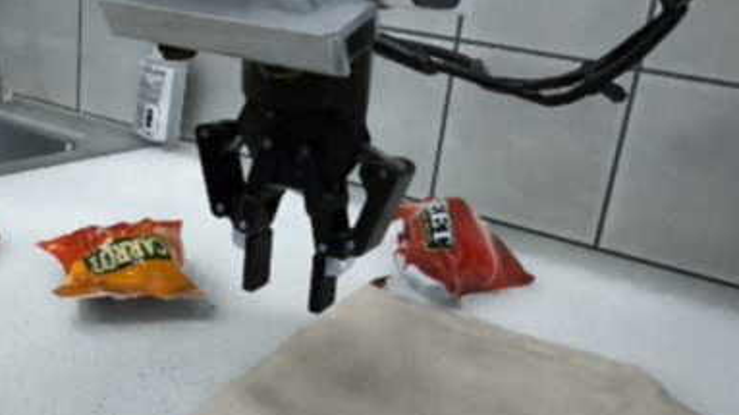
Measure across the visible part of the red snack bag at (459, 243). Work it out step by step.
Physical span ≈ 8.7 cm
Edges: (452, 197), (467, 293)
Apparent span = √((467 - 452)² + (293 - 197)²) = 97 px
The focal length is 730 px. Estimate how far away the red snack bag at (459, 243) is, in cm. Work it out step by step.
Depth = focal length · physical span / apparent span = 730 · 8.7 / 97 = 65.5 cm
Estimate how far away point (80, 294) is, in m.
0.505
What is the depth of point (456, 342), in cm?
55.1
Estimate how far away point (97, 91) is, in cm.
112.6
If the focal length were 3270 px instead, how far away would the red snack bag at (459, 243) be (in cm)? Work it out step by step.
Depth = focal length · physical span / apparent span = 3270 · 8.7 / 97 = 293.3 cm
